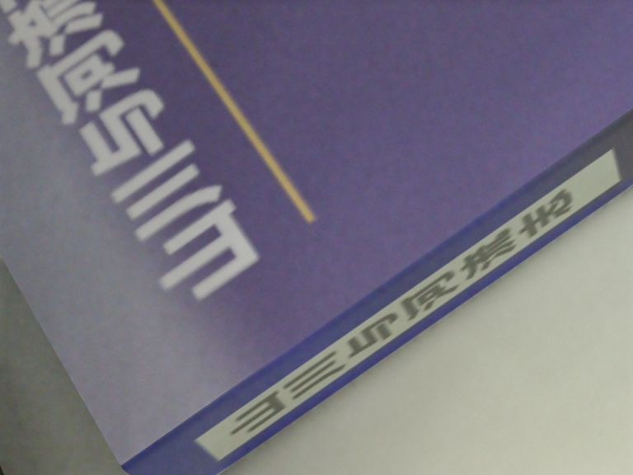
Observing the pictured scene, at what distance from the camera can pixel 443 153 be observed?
405 millimetres

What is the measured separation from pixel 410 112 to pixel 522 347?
0.065 m

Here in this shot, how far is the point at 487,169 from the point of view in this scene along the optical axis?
40.0 centimetres

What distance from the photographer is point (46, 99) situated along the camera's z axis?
17.46 inches

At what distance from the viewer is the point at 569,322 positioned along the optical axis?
16.45 inches

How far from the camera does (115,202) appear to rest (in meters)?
0.425

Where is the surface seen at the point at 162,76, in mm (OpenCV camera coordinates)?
(-40, -42, 436)

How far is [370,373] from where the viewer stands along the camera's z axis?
427 millimetres

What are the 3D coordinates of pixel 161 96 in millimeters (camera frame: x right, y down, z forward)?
(-40, -36, 434)

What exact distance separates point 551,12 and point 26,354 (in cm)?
16.8

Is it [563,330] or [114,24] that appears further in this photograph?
[114,24]

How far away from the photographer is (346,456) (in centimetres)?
42.0

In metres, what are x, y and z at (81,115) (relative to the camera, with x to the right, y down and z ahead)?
(-0.061, -0.032, 0.438)

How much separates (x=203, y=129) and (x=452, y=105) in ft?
0.210

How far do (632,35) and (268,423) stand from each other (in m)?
0.130

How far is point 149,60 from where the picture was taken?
43.9 centimetres

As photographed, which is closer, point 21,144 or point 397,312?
point 397,312

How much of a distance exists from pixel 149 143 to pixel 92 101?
0.022 m

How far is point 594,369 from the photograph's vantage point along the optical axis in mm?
411

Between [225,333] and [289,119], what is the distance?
58 mm

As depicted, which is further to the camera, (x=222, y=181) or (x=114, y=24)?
(x=114, y=24)
